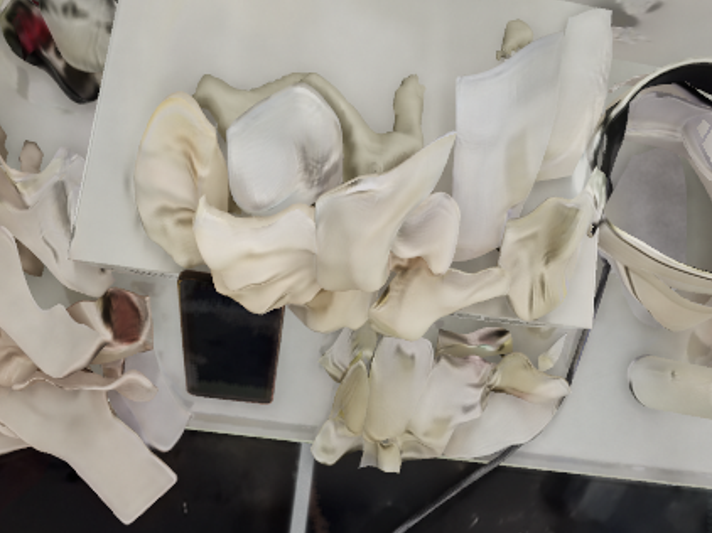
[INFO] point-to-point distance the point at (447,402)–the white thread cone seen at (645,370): 20 cm
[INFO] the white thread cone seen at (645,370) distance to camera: 52 cm
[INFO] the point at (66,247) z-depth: 44 cm
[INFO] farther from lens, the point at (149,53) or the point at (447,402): The point at (447,402)
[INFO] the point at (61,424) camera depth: 43 cm
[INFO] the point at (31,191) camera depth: 44 cm
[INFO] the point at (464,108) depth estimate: 38 cm
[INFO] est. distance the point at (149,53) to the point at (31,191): 15 cm
